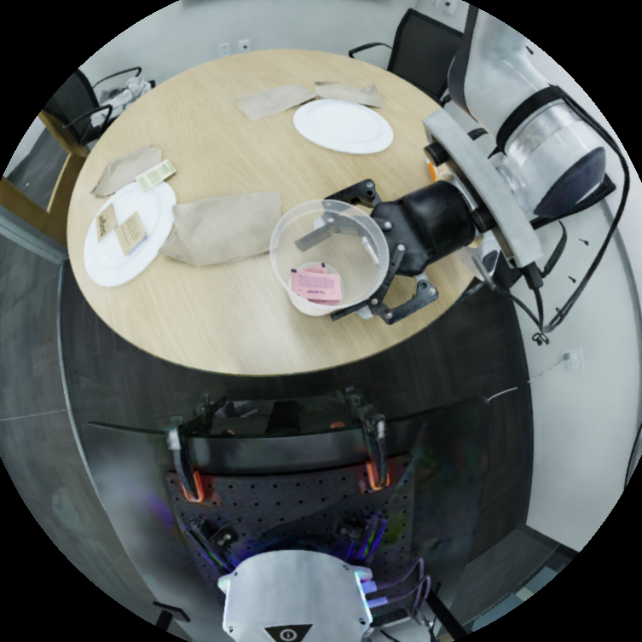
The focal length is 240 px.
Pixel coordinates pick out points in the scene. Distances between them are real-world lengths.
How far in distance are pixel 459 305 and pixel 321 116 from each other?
112.6 cm

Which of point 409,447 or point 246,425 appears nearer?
point 409,447

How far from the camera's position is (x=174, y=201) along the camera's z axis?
274 mm

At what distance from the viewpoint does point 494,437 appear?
1043 millimetres

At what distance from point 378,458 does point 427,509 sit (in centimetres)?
15.6

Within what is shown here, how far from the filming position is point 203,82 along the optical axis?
329 mm

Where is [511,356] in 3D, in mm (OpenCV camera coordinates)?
(1156, 220, 1132)

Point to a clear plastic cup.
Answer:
(297, 245)

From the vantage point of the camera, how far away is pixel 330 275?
0.279 metres

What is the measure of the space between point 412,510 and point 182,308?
0.390 metres

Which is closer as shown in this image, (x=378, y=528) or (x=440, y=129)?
(x=440, y=129)

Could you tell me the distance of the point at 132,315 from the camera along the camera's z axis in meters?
0.248

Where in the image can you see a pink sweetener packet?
(328, 289)

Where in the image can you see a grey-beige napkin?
[195,238]

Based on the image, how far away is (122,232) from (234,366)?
0.260 meters

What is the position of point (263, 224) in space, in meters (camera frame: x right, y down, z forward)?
(-0.073, -0.122, 0.281)

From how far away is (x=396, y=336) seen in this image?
288mm

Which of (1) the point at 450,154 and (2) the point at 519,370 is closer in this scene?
(1) the point at 450,154

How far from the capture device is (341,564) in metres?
0.167

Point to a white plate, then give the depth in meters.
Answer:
(344, 127), 0.323 meters

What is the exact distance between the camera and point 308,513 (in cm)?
21.6
